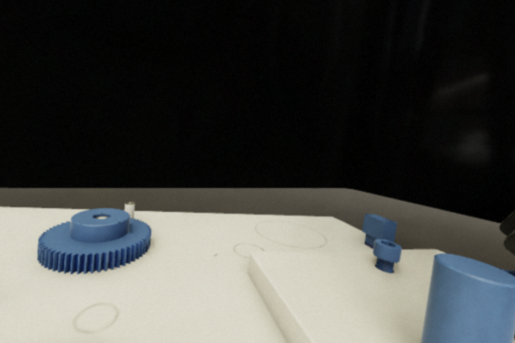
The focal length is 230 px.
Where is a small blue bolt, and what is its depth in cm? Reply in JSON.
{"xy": [387, 254], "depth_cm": 12.4}
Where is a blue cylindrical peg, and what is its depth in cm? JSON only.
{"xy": [485, 291], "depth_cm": 5.4}
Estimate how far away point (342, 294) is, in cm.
10.1
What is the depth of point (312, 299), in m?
0.095
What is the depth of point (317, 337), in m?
0.076
